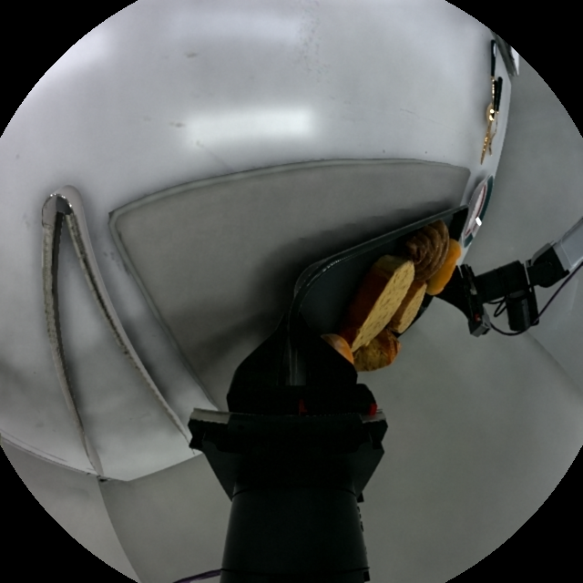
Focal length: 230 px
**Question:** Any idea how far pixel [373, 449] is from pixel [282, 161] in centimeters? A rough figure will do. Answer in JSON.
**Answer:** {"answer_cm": 14}

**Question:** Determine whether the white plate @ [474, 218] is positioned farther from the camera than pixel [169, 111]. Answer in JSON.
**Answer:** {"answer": true}

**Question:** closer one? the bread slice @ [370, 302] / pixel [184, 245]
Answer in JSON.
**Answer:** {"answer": "pixel [184, 245]"}

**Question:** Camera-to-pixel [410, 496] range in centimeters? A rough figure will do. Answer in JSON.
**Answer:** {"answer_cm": 24}

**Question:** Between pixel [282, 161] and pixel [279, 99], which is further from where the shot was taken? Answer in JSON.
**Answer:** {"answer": "pixel [282, 161]"}

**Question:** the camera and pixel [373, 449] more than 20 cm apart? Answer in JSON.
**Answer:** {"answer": false}

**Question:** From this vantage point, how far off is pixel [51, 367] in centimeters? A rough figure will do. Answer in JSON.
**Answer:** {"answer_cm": 8}

